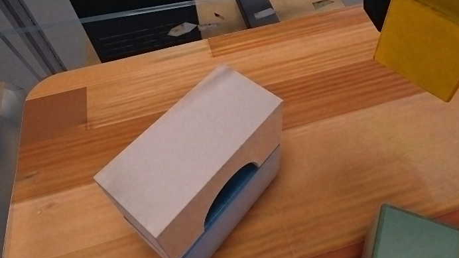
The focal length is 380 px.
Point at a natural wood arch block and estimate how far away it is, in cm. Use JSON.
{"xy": [201, 141], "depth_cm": 12.4}
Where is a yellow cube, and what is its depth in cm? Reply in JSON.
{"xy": [418, 50], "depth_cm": 11.4}
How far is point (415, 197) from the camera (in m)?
0.171
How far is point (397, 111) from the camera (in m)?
0.200
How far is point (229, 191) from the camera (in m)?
0.145
